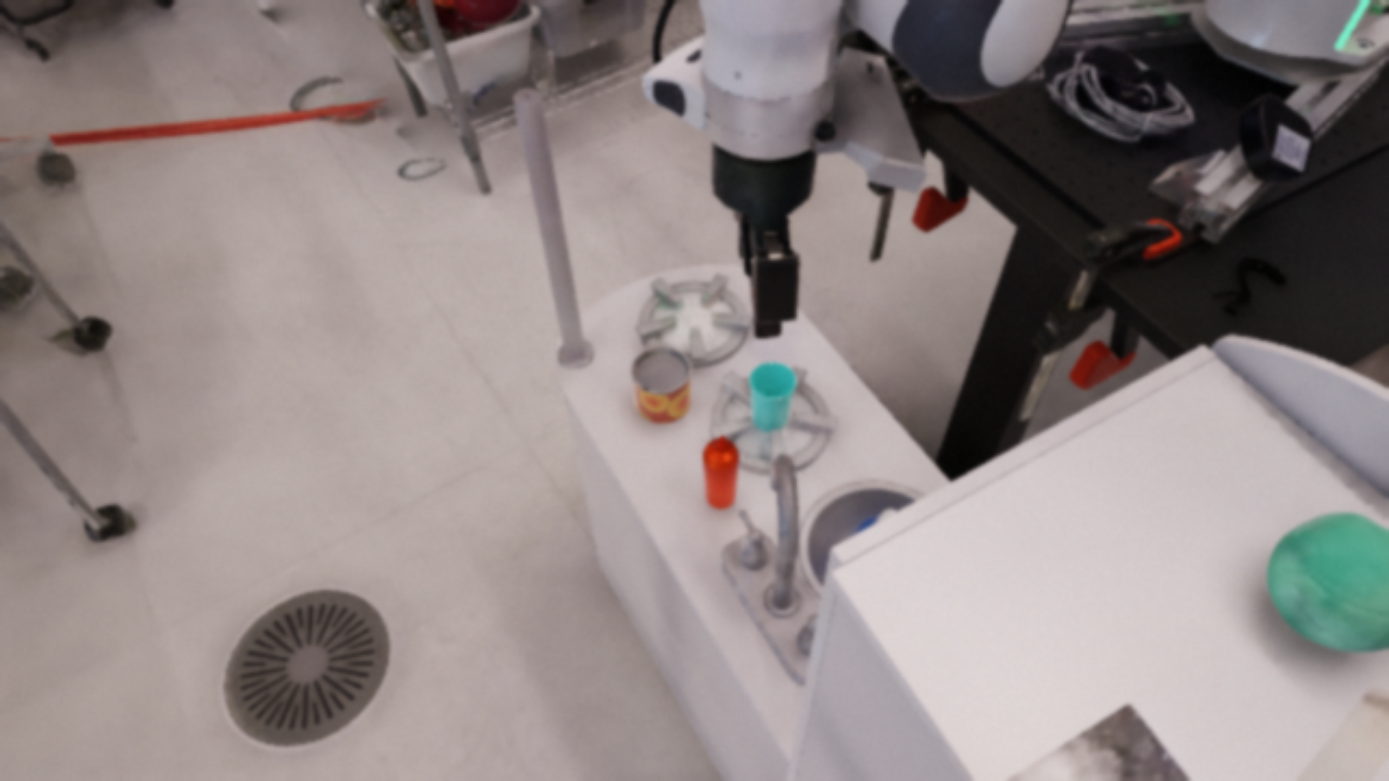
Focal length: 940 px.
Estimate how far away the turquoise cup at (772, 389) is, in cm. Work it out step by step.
Actual span ≈ 7.1 cm
Edge pixels: (772, 362), (772, 429)
Span in pixels = 429 − 362 = 67 px
Distance from the camera = focal length × actual span / span in pixels = 940 × 7.1 / 67 = 99.6 cm
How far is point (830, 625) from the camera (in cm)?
57.1
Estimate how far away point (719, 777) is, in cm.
123.5
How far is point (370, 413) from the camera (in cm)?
161.5
